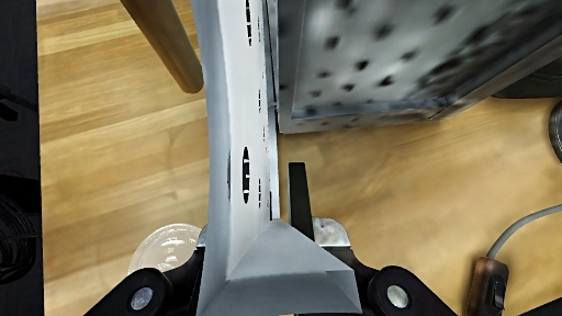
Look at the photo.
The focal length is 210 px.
How far is the desk lamp cable @ (526, 219) from me, looking through this camera?
222 mm
How far is pixel (113, 43) from me, looking through this camera?
296 mm
How far is pixel (373, 175) from me, looking through this camera?
249 mm
How far is the hammer @ (147, 17) from me, looking through this camera?
118 mm
